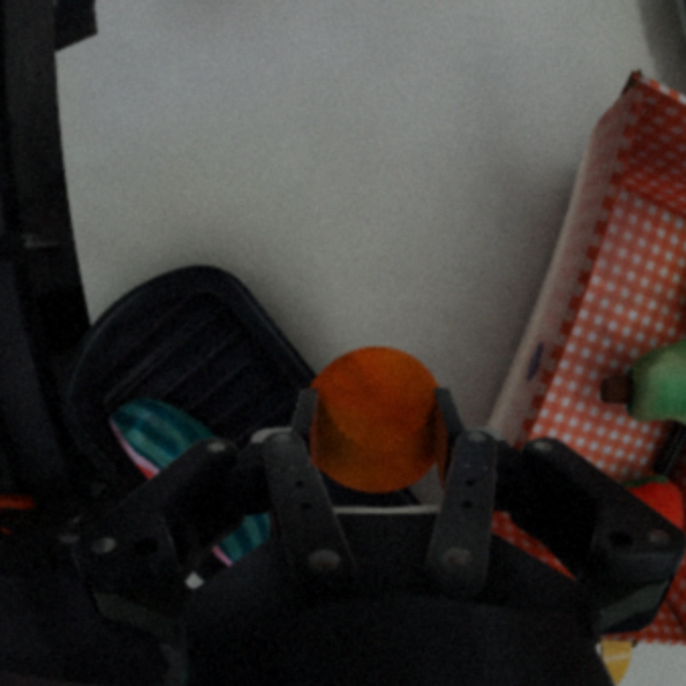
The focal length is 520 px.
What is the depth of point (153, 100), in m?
0.27
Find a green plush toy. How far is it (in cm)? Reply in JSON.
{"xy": [678, 372], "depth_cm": 23.9}
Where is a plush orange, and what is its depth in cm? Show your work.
Position in the image: (360, 427)
Edges: (374, 347), (374, 492)
Size in the image = 492 - 347 = 145 px
Actual size ≈ 5.3 cm
Distance = focal length * actual size / size in the image = 520 * 5.3 / 145 = 19.0 cm
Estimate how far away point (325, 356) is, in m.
0.30
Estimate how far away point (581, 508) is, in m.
0.12
